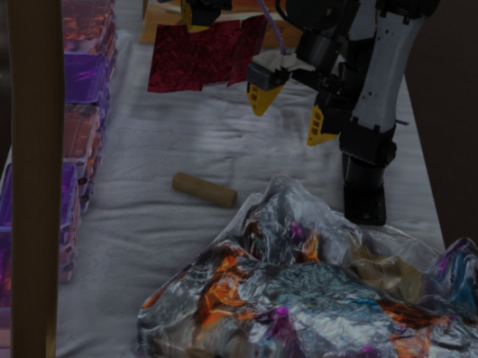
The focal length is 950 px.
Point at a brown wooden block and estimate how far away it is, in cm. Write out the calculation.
Location: (227, 195)
Opposite edges: (172, 179), (237, 201)
Span in the image = sqrt((237 - 172)^2 + (201 - 179)^2) = 69 px
Actual span: about 12.2 cm
Distance = focal length * actual span / span in the image = 950 * 12.2 / 69 = 168.0 cm
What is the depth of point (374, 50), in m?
1.51
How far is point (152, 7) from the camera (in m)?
2.03
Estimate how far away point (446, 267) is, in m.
1.40
